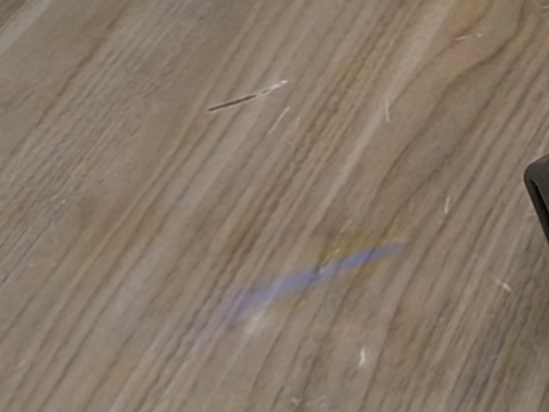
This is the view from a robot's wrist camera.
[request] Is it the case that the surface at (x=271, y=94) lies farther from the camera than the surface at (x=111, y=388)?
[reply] Yes.
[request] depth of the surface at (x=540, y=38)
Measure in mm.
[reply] Approximately 578 millimeters.
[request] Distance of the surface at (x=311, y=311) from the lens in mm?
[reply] Approximately 479 millimeters.
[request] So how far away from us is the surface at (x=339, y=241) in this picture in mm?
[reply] Approximately 501 millimeters.
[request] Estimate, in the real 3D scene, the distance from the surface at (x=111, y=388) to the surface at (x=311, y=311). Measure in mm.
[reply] Approximately 78 millimeters.
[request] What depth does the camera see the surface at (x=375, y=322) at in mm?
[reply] Approximately 474 millimeters.
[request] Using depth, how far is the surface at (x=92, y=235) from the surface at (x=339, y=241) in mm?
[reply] Approximately 97 millimeters.
